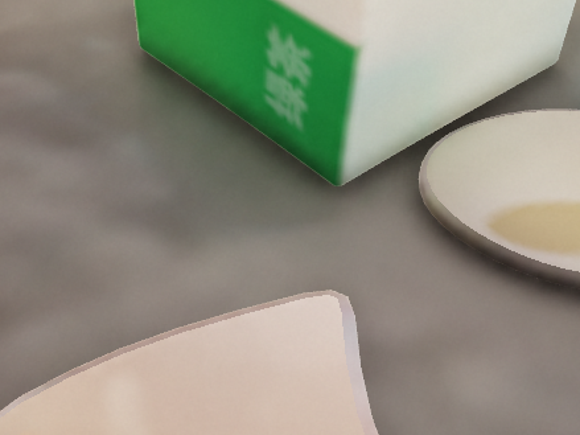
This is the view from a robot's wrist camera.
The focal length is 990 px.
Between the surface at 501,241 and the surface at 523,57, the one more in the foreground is the surface at 501,241.
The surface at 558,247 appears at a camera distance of 19.9 centimetres.
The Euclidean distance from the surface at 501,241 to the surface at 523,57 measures 5.9 centimetres.
